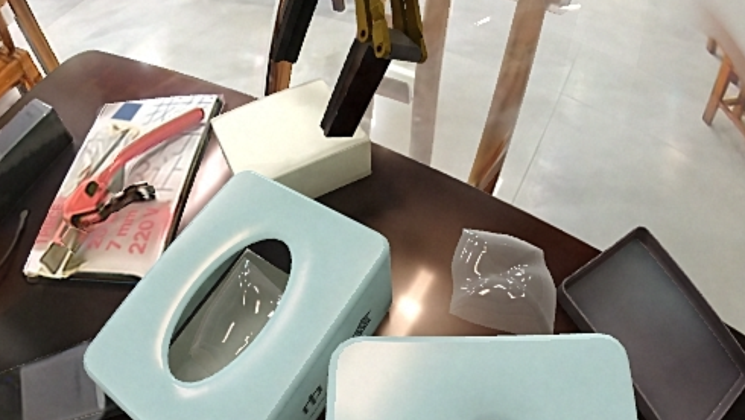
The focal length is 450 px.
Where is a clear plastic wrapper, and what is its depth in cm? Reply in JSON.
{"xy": [493, 291], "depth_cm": 29.2}
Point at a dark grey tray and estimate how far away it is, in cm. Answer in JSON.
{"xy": [627, 291], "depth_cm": 30.0}
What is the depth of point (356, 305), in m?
0.222
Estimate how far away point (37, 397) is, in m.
0.247
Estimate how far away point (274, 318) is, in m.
0.216
